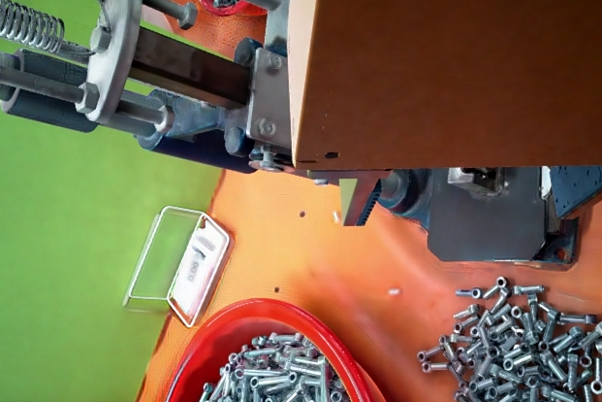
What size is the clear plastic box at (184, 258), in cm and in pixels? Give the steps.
Actual size: about 13.7 cm
Endpoints: (167, 299), (204, 213)
Apparent size = sqrt((204 - 167)^2 + (299 - 213)^2) = 94 px
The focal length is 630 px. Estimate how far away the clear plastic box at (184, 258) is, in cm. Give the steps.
Distance = focal length * actual size / apparent size = 630 * 13.7 / 94 = 91.8 cm
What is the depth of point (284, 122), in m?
0.364
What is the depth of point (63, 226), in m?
0.756
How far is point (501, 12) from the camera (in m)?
0.116
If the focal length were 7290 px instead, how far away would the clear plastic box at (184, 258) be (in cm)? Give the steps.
Distance = focal length * actual size / apparent size = 7290 * 13.7 / 94 = 1062.5 cm
